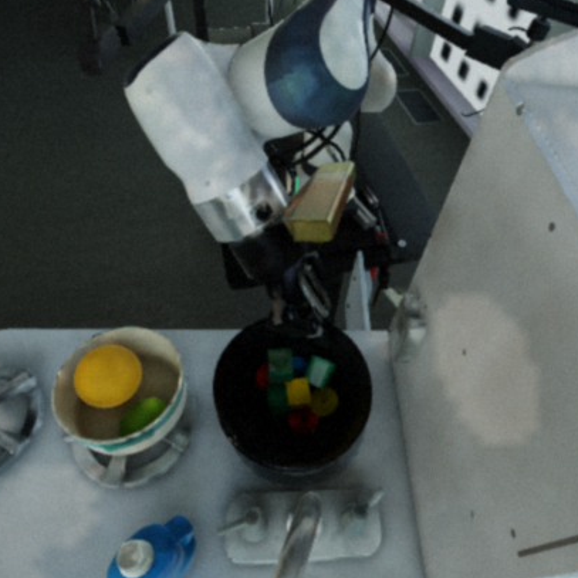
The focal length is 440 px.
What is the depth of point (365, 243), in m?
1.14
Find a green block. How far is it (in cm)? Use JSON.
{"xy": [280, 368], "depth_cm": 49.9}
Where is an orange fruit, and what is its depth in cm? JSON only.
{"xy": [107, 382], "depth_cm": 44.4}
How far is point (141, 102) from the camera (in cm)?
36.8
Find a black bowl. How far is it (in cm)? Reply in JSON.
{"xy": [266, 436], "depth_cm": 49.1}
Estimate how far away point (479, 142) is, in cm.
34.3
